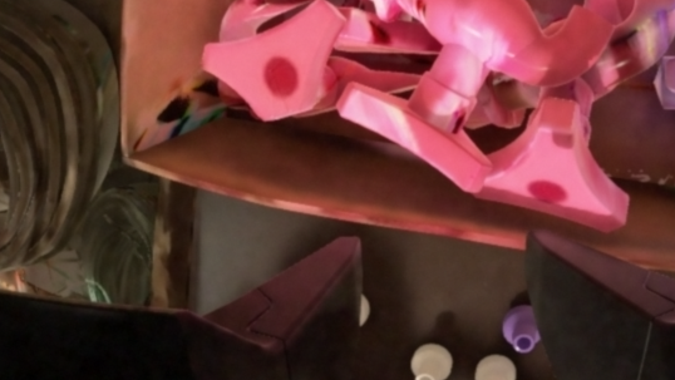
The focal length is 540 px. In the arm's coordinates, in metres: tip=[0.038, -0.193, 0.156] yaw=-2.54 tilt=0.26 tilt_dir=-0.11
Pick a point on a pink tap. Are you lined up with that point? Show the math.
Pink tap: pixel (491, 33)
Where the gripper would land: (475, 183)
Error right in the picture ≈ 0.009 m
Error up in the picture ≈ 0.052 m
Picture right, in the arm's axes = (cos(yaw), sin(yaw)) = (cos(-2.54), sin(-2.54)) = (-0.824, -0.566)
Picture up, in the arm's axes = (-sin(yaw), cos(yaw)) = (0.566, -0.824)
Move = error right × picture right + error up × picture up = 0.009 × (-0.824, -0.566) + 0.052 × (0.566, -0.824) = (0.022, -0.048) m
Goal = tip + move = (0.038, -0.193) + (0.022, -0.048) = (0.060, -0.241) m
Distance to move = √(0.022² + (-0.048)²) = 0.053 m
Lined up (within 0.02 m)? 0.053 ≥ 0.02, so no
